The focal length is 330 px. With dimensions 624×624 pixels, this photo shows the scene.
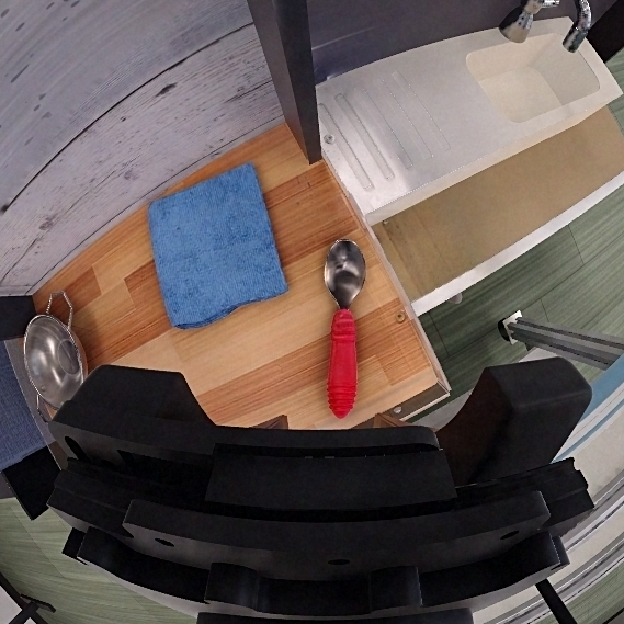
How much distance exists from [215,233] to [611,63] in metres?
1.546

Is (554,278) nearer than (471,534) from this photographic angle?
No

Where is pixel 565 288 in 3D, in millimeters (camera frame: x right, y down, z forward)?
(703, -43, 719)

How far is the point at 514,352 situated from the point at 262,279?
77.5 centimetres

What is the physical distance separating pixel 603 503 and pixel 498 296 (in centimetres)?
56.5

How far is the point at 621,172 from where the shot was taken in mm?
281

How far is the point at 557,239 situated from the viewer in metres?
0.707

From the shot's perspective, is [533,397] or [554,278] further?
[554,278]

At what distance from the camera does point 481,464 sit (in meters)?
0.050

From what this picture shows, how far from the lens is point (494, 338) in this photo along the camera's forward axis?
29.47 inches

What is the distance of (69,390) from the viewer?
0.268 m

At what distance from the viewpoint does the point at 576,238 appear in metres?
0.700

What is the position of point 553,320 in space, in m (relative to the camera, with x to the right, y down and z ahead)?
(0.660, 0.043, 0.731)

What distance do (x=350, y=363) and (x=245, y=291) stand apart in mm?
95

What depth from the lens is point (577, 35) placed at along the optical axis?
0.124 m

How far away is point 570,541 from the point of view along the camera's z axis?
0.263 m

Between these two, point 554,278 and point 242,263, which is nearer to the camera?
point 242,263

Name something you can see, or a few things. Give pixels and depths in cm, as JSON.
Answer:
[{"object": "blue cloth", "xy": [212, 219], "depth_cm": 24.1}, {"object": "spoon", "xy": [345, 268], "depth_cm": 24.1}, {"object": "silver container", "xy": [48, 350], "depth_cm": 26.9}]
